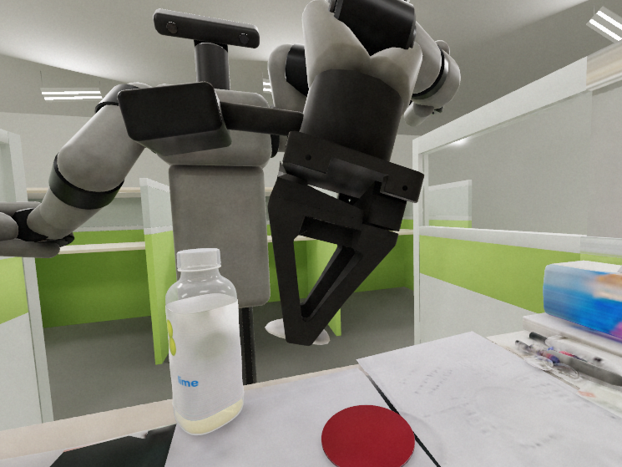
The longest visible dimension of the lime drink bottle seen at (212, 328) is 155 millimetres.
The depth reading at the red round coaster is 275 millimetres.
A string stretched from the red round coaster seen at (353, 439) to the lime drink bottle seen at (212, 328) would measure 168 millimetres.
